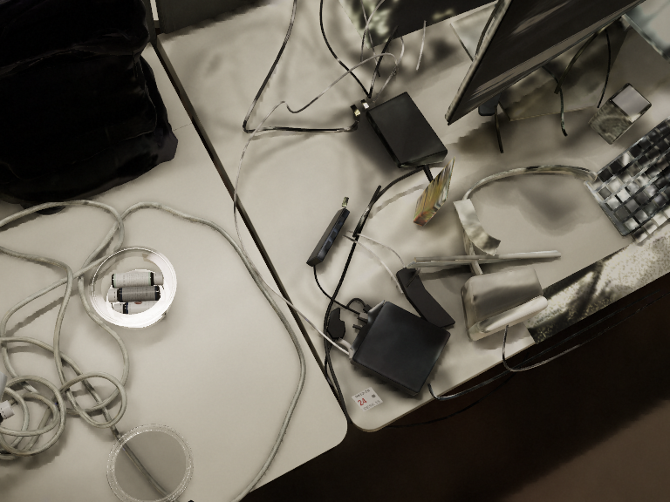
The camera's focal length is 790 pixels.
Estimate the distance between the camera and the tangled cables at 95,318. Answer in meters.

1.19

What's the range from the camera to the black power brick at 404,140? Answer in meters.

1.38

If I'm looking through this camera, how far away is the spot at pixel 399,421? Answer in meters.

1.97

Say the depth of the clear plastic container at 104,269. Answer in meters.

1.20

Checking: how far is the snack package at 427,199 from my camera right now? Answer in meters.

1.30

In this picture, how far from the camera is the spot at pixel 30,190? Answer in meters.

1.26

Find the depth of the spot at pixel 321,167. Answer in meters.

1.37

